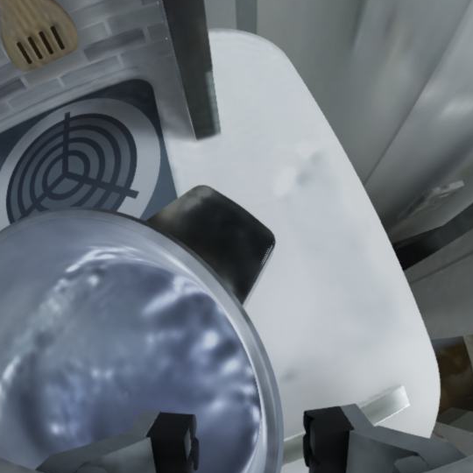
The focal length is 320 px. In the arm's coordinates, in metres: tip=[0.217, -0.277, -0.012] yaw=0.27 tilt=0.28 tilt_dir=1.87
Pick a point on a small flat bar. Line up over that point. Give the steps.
Small flat bar: at (393, 405)
Spot straight below the gripper: (251, 408)
Offset right in the image ≈ 0.061 m
Offset up in the image ≈ -0.005 m
Image right, in the arm's axes = (cos(yaw), sin(yaw)) = (cos(0.27), sin(0.27)) = (0.964, 0.267)
Image up, in the arm's axes = (-sin(yaw), cos(yaw)) = (-0.267, 0.964)
Move = offset right * image right + offset up * image up = 0.061 * (0.964, 0.267) + (-0.005) * (-0.267, 0.964) = (0.060, 0.011) m
New position = tip + move = (0.217, -0.277) + (0.060, 0.011) = (0.277, -0.266) m
Length of the move = sqrt(0.060^2 + 0.011^2) = 0.061 m
Lined up to begin with (within 0.02 m)? 0.061 >= 0.02, so no
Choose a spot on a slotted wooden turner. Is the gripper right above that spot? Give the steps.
Slotted wooden turner: at (35, 32)
Spot straight below the gripper: (251, 408)
Offset right in the image ≈ -0.116 m
Offset up in the image ≈ 0.184 m
Image right, in the arm's axes = (cos(yaw), sin(yaw)) = (cos(0.27), sin(0.27)) = (0.964, 0.267)
Image up, in the arm's axes = (-sin(yaw), cos(yaw)) = (-0.267, 0.964)
Move = offset right * image right + offset up * image up = -0.116 * (0.964, 0.267) + 0.184 * (-0.267, 0.964) = (-0.161, 0.146) m
New position = tip + move = (0.217, -0.277) + (-0.161, 0.146) = (0.056, -0.131) m
Length of the move = sqrt((-0.161)^2 + 0.146^2) = 0.217 m
Lined up (within 0.02 m)? 0.217 >= 0.02, so no
